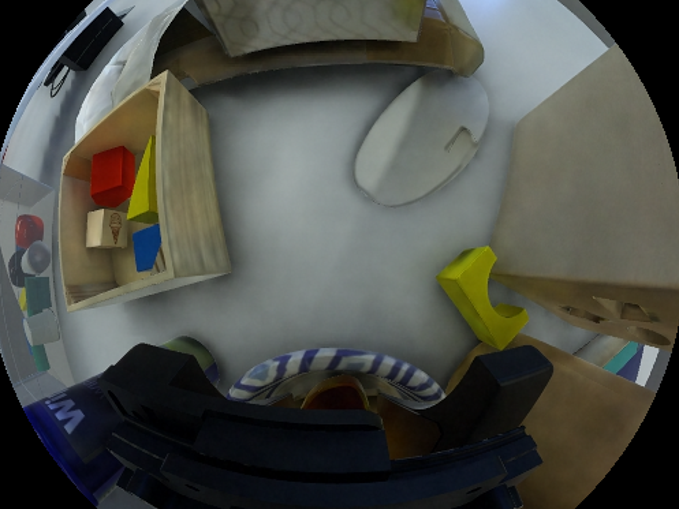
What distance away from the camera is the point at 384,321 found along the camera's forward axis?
0.149 m

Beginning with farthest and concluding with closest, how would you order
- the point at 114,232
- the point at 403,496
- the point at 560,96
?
the point at 114,232
the point at 560,96
the point at 403,496

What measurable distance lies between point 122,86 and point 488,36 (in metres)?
0.359

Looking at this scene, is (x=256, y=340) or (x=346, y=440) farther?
(x=256, y=340)

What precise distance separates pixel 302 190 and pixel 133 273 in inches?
6.22

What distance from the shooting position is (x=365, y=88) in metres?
0.151

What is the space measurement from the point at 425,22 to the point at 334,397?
0.244m

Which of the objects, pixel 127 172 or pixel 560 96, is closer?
pixel 560 96

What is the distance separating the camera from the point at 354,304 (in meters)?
0.149

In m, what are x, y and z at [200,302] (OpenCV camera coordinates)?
(-0.100, 0.034, 0.151)

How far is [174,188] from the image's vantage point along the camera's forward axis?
100 millimetres

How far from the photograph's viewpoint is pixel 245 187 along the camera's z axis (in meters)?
0.151

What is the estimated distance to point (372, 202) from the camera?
15.0cm

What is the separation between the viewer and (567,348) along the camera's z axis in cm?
14.6

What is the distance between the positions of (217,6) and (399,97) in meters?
0.123

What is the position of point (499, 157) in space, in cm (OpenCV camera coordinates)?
(12.5, -7.5, 14.9)

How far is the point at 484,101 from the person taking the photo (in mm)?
140
